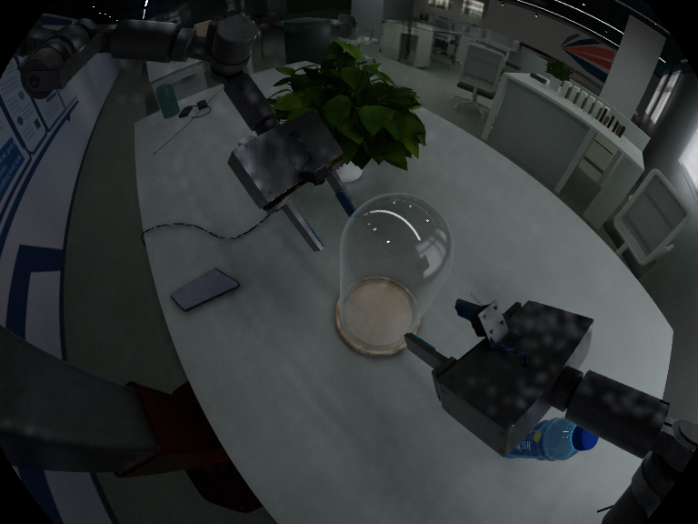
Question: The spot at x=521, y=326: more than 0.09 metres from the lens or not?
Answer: Yes.

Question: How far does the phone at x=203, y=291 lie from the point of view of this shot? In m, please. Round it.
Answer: Roughly 0.53 metres from the viewpoint.

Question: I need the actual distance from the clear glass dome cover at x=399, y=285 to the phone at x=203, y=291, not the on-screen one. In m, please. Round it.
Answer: Best guess: 0.44 metres.

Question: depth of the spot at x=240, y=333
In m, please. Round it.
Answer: Roughly 0.49 metres from the viewpoint.

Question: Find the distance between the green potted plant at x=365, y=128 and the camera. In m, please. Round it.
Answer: The camera is 0.47 metres from the green potted plant at x=365, y=128.

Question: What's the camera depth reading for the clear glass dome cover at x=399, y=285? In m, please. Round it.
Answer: The clear glass dome cover at x=399, y=285 sits about 0.28 metres away.

